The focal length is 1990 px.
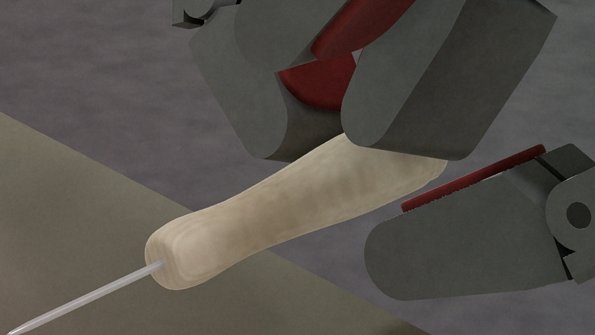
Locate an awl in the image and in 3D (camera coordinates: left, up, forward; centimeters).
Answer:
(304,185), at (-0.2, -0.5, 51.0)

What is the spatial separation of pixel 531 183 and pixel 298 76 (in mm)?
119

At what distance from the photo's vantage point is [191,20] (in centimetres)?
56.9

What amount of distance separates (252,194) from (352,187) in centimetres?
2.9

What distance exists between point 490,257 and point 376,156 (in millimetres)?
90

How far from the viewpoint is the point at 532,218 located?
0.431 m

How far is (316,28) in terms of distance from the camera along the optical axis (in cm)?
45.3

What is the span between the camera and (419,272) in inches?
17.76

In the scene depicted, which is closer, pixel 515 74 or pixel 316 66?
pixel 515 74

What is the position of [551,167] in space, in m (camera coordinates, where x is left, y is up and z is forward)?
(-0.057, 0.000, 0.447)

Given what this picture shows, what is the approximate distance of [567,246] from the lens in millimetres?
426

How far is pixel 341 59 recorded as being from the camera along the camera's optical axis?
0.558 meters

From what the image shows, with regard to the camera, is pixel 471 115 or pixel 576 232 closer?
pixel 576 232

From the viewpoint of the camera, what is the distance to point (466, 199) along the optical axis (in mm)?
440

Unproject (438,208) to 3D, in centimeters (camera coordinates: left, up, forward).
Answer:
(-3.2, -0.9, 44.5)

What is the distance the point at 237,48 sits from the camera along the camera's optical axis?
550 millimetres

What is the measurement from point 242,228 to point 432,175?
0.071 meters

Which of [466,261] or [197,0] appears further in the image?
[197,0]
